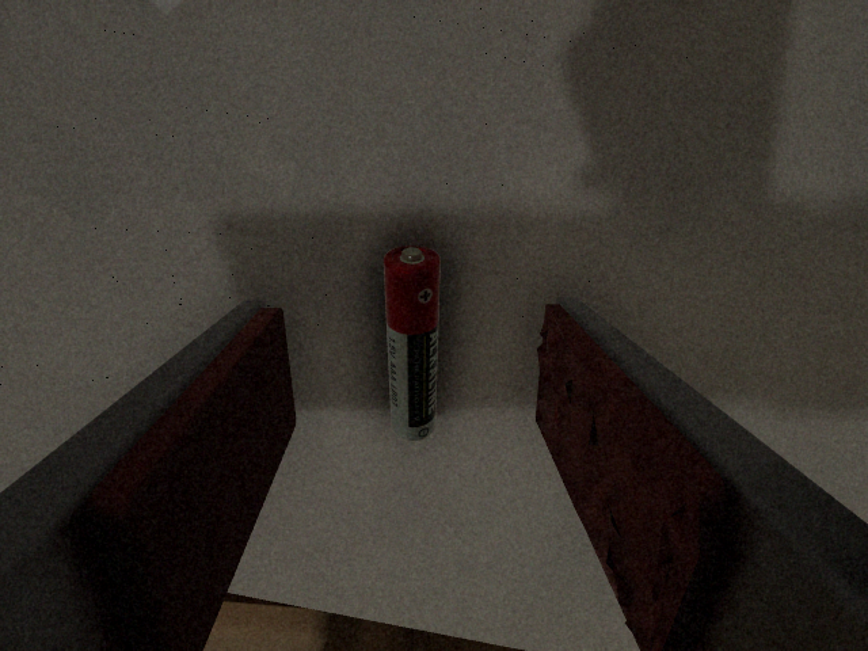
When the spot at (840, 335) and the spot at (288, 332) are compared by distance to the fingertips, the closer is the spot at (288, 332).
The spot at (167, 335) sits 10 cm from the camera.
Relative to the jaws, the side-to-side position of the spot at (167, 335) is 5 cm left.
